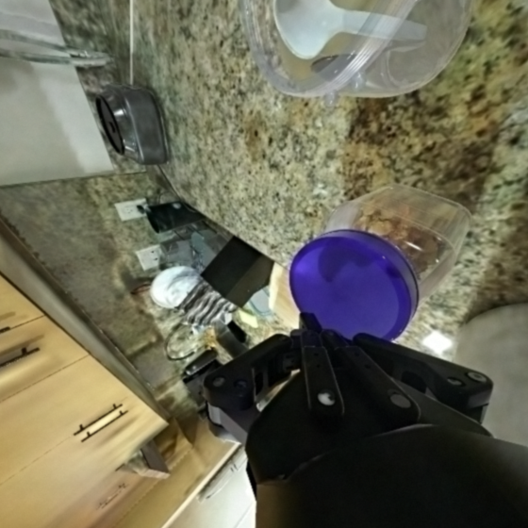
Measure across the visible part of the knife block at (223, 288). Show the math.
Physical size ≈ 16.7 cm
Edges: (202, 270), (244, 306)
Size in the image = √((244 - 202)² + (306 - 270)²) = 55 px
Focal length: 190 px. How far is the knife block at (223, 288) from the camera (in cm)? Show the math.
Depth = focal length × physical size / size in the image = 190 × 16.7 / 55 = 57.7 cm
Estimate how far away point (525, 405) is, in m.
0.135
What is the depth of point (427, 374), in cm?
9.1
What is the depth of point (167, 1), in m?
0.353
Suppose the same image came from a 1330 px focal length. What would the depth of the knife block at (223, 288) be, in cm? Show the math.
Depth = focal length × physical size / size in the image = 1330 × 16.7 / 55 = 403.8 cm
